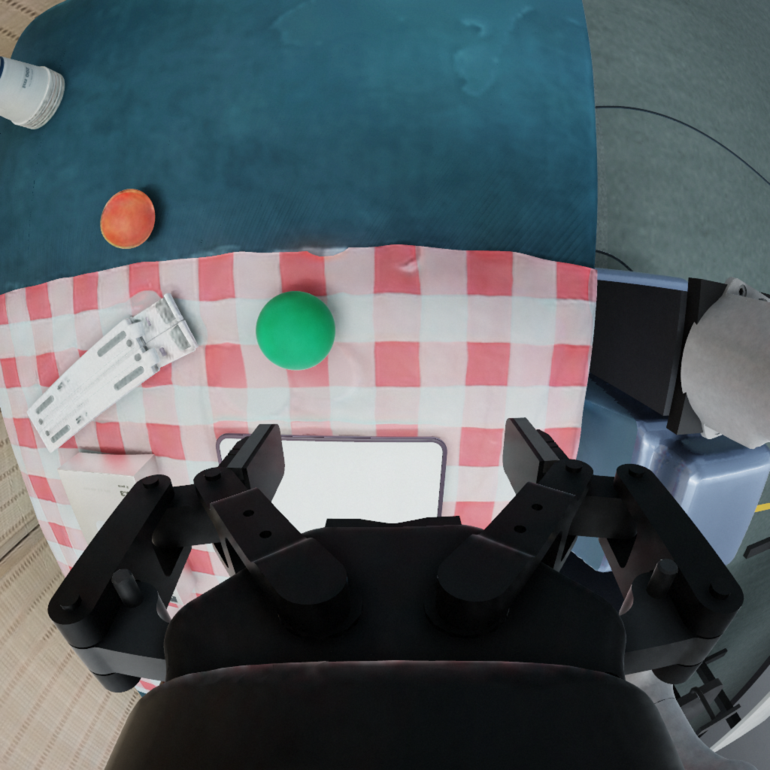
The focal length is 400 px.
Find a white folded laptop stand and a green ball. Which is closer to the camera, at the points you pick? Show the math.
White folded laptop stand: at (128, 351), depth: about 32.7 cm
Green ball: at (303, 316), depth: about 28.2 cm
Depths: 28.2 < 32.7
Closer to the camera: green ball
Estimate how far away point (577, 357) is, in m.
0.340
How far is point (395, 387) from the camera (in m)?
0.354
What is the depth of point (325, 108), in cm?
28.3
